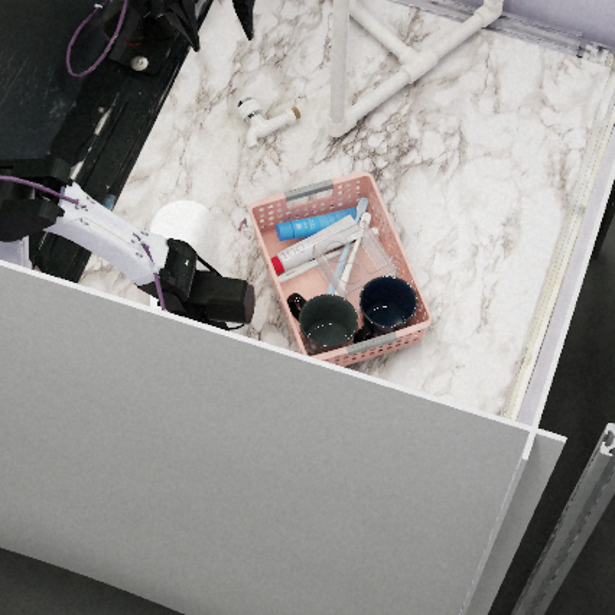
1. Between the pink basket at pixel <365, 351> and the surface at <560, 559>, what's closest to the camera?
the surface at <560, 559>
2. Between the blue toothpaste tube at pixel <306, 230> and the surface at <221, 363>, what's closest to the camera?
the surface at <221, 363>
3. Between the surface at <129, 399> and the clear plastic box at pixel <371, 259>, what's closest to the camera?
the surface at <129, 399>
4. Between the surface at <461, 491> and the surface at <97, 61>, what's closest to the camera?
the surface at <461, 491>
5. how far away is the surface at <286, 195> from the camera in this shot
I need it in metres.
Looks like 2.36 m.
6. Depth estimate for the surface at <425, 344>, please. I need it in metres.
Roughly 2.34 m from the viewpoint.
